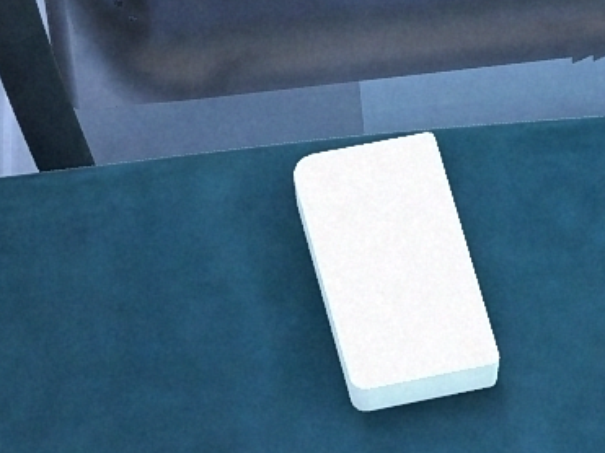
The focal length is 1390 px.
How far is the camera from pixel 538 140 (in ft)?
1.011

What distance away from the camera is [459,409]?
275 mm

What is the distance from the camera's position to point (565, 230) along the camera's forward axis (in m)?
0.296

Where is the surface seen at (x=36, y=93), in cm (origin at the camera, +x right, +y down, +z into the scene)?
(-6.2, -3.1, 32.4)

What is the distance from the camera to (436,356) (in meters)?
0.268

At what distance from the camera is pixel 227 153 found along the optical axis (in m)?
0.312

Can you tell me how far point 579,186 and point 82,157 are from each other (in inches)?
4.73

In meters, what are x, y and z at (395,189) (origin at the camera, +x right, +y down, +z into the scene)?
(0.019, -0.008, 0.289)

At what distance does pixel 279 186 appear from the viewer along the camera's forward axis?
30.6cm

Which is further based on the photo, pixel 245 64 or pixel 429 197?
pixel 245 64

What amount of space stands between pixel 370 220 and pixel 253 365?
0.038 m

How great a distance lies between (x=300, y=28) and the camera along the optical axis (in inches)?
19.84

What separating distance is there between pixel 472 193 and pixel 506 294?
2.6 centimetres

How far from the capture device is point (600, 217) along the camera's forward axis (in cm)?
29.7

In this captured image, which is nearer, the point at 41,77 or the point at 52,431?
the point at 52,431

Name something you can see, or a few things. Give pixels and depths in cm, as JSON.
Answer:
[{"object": "white eraser block", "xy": [385, 215], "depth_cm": 28.5}]

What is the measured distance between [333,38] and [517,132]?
208 millimetres
